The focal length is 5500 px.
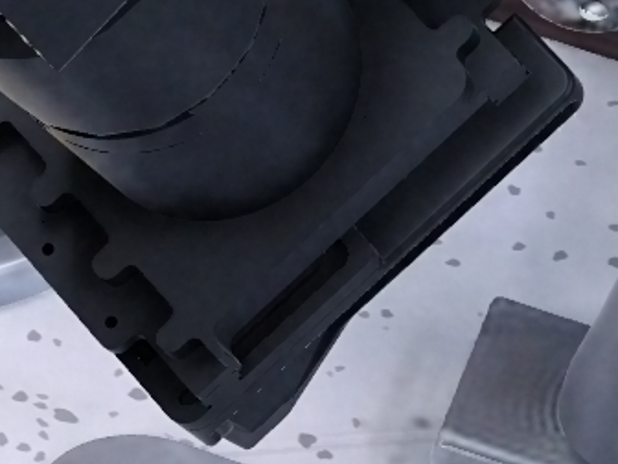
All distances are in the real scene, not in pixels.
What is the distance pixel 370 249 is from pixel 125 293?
4.7 centimetres

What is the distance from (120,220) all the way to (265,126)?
0.162 ft

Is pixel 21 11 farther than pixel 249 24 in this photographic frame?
No

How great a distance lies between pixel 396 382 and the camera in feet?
4.213

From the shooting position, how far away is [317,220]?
102.4 cm

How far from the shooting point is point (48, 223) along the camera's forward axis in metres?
1.046

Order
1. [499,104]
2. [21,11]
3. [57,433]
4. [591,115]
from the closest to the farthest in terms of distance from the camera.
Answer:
[21,11] → [499,104] → [57,433] → [591,115]

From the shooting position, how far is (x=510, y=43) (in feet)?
3.435

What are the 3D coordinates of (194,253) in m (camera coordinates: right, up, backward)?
(-0.022, -0.004, -1.029)

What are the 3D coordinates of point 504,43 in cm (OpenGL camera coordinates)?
(3.7, 3.6, -104.7)

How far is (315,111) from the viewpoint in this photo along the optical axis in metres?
1.011

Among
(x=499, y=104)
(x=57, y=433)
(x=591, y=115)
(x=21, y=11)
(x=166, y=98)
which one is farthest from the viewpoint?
(x=591, y=115)

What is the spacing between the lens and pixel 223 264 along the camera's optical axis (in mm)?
1027

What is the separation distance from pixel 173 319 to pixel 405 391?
0.261m

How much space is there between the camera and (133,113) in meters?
0.968

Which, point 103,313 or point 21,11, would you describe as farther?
point 103,313

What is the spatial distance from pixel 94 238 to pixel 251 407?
0.075 metres

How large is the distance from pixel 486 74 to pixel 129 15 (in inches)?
4.47

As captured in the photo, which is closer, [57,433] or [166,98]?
[166,98]

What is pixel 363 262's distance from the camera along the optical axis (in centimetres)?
103.7

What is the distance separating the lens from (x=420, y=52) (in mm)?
1026

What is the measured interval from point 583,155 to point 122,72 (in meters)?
0.413

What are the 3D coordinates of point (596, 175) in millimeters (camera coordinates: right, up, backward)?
(70, 14, -1346)
